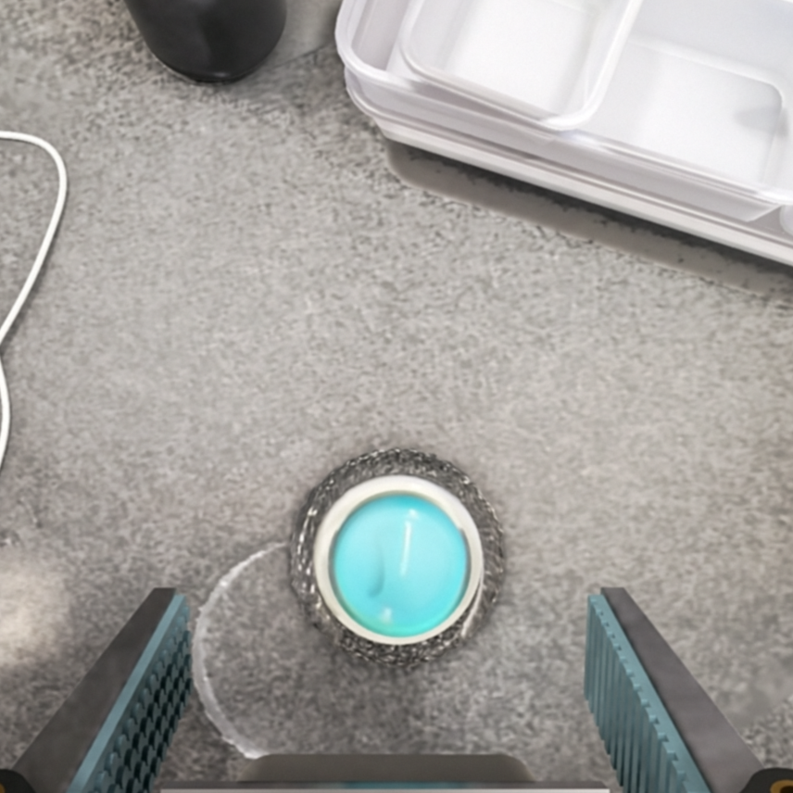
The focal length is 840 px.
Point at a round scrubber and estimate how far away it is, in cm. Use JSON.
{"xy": [405, 591], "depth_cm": 31.0}
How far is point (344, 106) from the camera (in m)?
0.39
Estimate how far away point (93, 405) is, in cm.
36.9
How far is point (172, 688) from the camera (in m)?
0.16
